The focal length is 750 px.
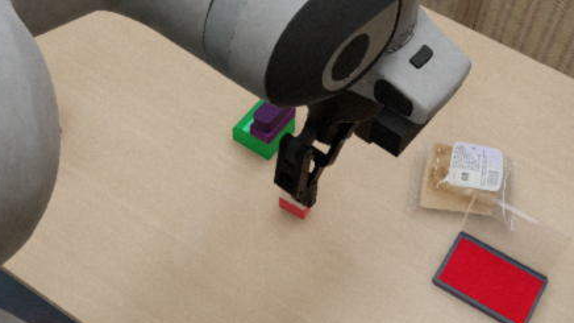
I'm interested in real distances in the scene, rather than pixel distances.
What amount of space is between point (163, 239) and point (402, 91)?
54.2 centimetres

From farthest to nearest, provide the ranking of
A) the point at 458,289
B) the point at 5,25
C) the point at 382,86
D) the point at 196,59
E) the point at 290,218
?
the point at 196,59 → the point at 290,218 → the point at 458,289 → the point at 382,86 → the point at 5,25

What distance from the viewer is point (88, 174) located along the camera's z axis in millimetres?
1024

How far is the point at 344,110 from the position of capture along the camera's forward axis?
56.6 centimetres

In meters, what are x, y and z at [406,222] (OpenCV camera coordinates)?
(0.157, 0.080, 0.987)

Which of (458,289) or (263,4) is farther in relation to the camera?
(458,289)

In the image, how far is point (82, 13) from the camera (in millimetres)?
422

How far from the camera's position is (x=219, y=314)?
0.917 meters

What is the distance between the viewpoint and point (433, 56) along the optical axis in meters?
0.520

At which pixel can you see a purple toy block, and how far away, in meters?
(266, 114), 0.984 meters

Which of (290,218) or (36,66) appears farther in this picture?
(290,218)

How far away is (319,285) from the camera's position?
938 mm

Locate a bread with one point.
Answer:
(440, 186)

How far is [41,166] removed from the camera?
0.262 m

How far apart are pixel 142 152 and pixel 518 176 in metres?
0.518

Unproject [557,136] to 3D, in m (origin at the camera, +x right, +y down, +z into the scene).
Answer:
(0.392, -0.036, 1.066)

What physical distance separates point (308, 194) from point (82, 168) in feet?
1.562

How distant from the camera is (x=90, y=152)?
3.425 feet

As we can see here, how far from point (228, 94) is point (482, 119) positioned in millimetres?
373
